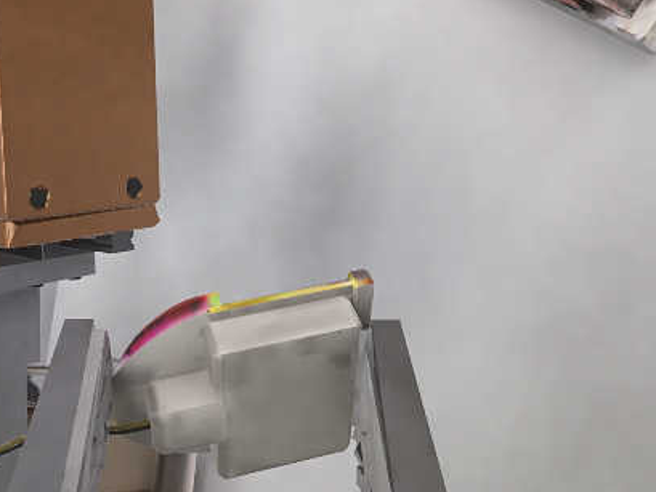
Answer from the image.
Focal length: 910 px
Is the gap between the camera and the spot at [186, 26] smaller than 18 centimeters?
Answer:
No
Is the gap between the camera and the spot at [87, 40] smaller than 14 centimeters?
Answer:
No
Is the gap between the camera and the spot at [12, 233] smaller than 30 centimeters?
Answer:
Yes
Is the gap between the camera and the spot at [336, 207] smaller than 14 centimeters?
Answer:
No
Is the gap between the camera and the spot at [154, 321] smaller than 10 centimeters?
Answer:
No
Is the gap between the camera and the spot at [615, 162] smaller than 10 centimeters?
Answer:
No
